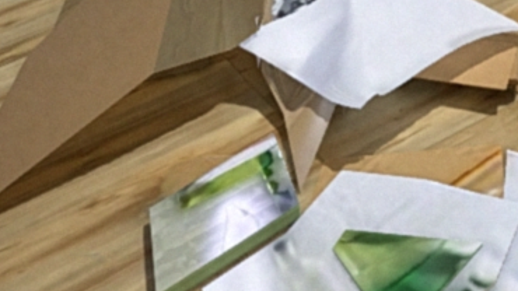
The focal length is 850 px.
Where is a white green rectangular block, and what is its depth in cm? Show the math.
Position in the image: (269, 199)
Edge pixels: (152, 260), (288, 172)
Size in pixels = sqrt((288 - 152)**2 + (260 - 172)**2) = 162 px
Actual size ~ 22.5 cm
Depth = focal length * actual size / size in pixels = 850 * 22.5 / 162 = 118.1 cm
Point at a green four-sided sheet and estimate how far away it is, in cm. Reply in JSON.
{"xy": [405, 269], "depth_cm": 105.2}
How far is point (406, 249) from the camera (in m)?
1.07
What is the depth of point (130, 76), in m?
1.24
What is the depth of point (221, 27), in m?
1.31
